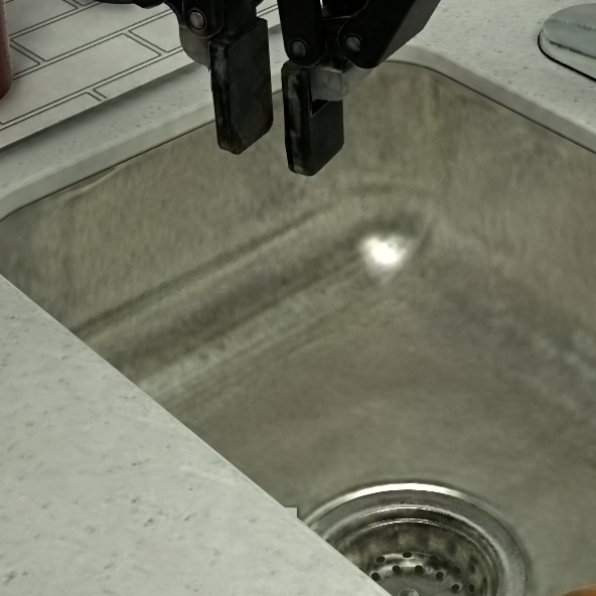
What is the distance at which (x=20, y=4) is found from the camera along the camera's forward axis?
872 mm

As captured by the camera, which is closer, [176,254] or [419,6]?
[419,6]

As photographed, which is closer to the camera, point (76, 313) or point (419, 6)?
point (419, 6)

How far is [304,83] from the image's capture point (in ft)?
1.48

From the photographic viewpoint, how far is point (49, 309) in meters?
0.79

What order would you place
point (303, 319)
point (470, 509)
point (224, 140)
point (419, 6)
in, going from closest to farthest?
1. point (419, 6)
2. point (224, 140)
3. point (470, 509)
4. point (303, 319)

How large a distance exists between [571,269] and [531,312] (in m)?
0.04

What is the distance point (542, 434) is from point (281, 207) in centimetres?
18.9

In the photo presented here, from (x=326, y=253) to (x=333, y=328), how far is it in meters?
0.05

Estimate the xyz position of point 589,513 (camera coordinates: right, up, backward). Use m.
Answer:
(0.140, -0.104, -0.762)

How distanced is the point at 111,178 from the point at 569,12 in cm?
25.3

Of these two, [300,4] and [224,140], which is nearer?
[300,4]

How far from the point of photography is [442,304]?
2.929 ft

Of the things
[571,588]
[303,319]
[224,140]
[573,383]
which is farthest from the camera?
[303,319]

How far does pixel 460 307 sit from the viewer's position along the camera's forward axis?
2.909ft

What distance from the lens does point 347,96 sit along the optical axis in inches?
33.82

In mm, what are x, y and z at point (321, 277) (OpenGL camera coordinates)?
(13, 12, -903)

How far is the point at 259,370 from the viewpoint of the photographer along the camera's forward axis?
2.817 feet

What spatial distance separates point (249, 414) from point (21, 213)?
0.543 feet

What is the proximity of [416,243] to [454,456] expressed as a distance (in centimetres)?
16.0

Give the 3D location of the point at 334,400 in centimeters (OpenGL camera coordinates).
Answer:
(1.9, -5.4, -83.9)

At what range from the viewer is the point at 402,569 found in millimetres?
780

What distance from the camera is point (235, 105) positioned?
47.5 centimetres
